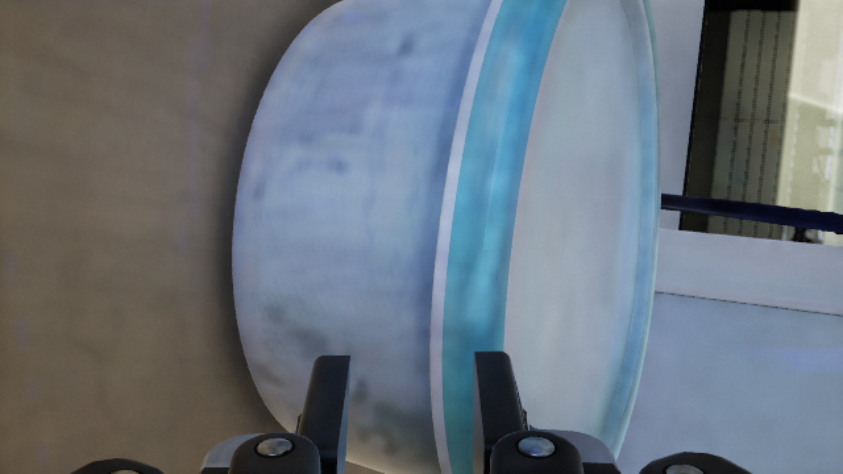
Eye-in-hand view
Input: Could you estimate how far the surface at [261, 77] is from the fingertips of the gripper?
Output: Roughly 10.9 cm.
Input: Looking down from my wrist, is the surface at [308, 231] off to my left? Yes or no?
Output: Yes.
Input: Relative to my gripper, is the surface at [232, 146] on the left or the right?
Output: Left.
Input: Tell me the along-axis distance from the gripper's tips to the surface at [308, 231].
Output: Roughly 5.5 cm.
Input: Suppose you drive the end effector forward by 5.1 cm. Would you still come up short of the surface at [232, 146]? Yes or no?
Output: Yes.
